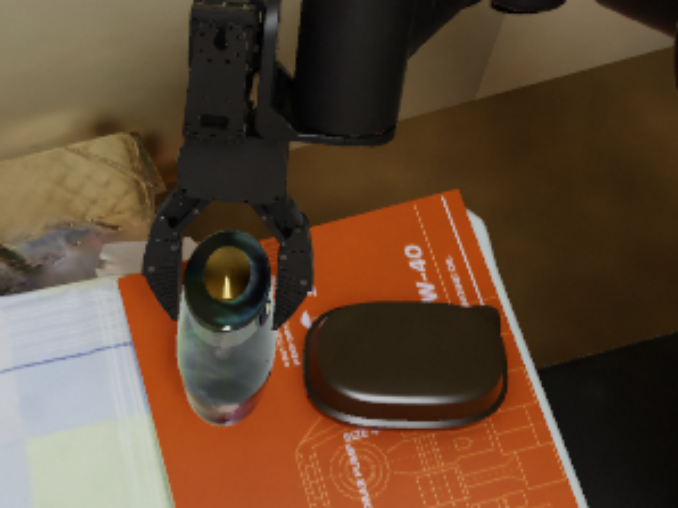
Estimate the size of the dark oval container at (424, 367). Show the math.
Physical size ≈ 19.1 cm
Edges: (303, 366), (507, 366)
Size in pixels = 507 - 303 = 204 px
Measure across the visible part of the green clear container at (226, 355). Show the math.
Physical size ≈ 17.0 cm
Edges: (226, 230), (226, 425)
Size in pixels = 425 - 230 = 195 px
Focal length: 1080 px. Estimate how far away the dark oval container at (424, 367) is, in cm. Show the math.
Depth = focal length × physical size / size in pixels = 1080 × 19.1 / 204 = 101.1 cm
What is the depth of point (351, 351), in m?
1.01
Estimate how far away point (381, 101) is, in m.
0.73
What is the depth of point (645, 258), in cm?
188.5
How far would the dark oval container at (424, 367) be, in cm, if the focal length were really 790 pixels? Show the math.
Depth = focal length × physical size / size in pixels = 790 × 19.1 / 204 = 74.0 cm
